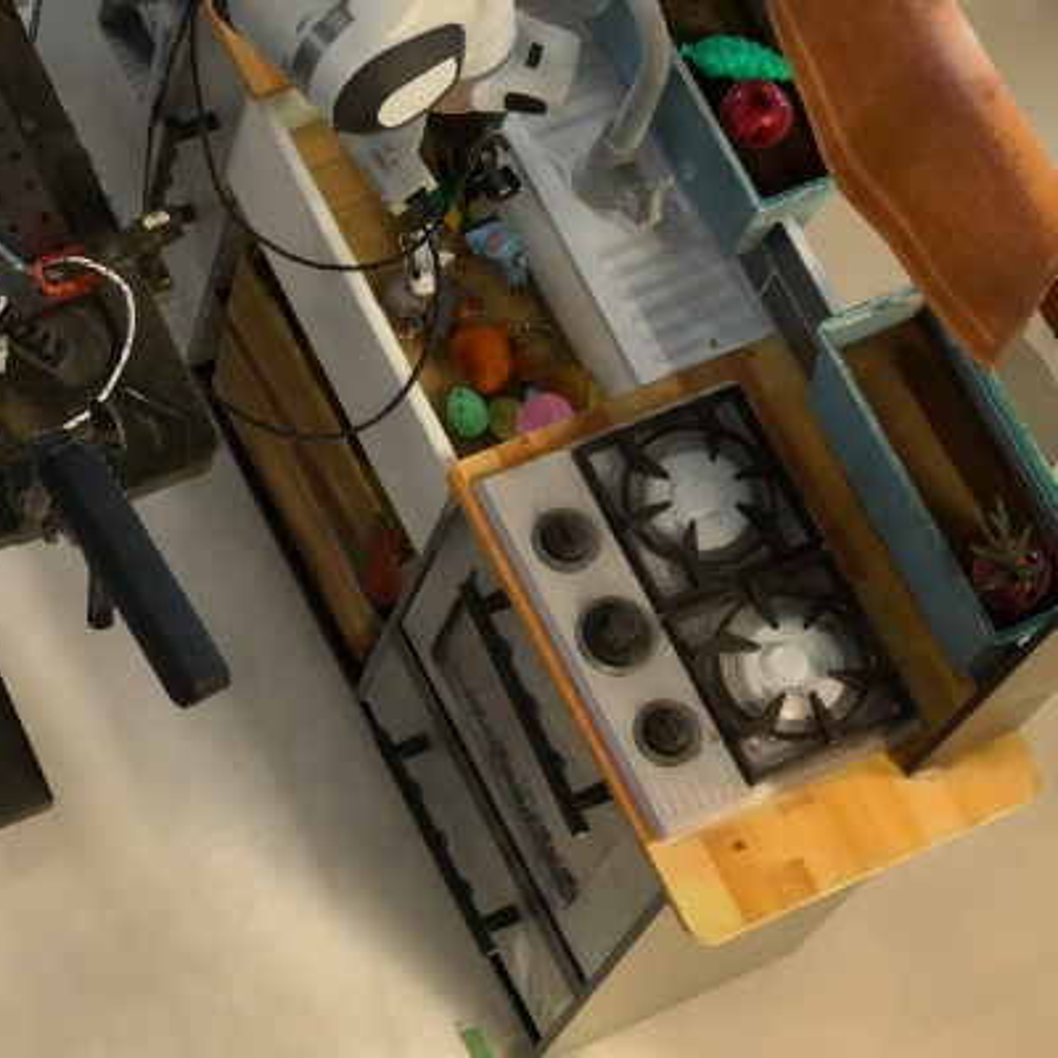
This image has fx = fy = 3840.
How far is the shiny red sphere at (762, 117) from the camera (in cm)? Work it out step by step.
Actual size ~ 4.9 cm
Opposite edges: (727, 94), (784, 132)
Apparent size = sqrt((784 - 727)**2 + (132 - 94)**2) = 69 px
Depth = focal length * actual size / apparent size = 3840 * 4.9 / 69 = 272.7 cm
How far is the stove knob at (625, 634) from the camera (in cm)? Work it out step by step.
Actual size ~ 4.8 cm
Opposite edges: (581, 634), (650, 634)
Apparent size = 650 - 581 = 69 px
Depth = focal length * actual size / apparent size = 3840 * 4.8 / 69 = 267.1 cm
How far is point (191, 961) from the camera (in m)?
3.224
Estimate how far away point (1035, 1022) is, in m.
3.297
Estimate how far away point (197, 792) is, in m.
3.281
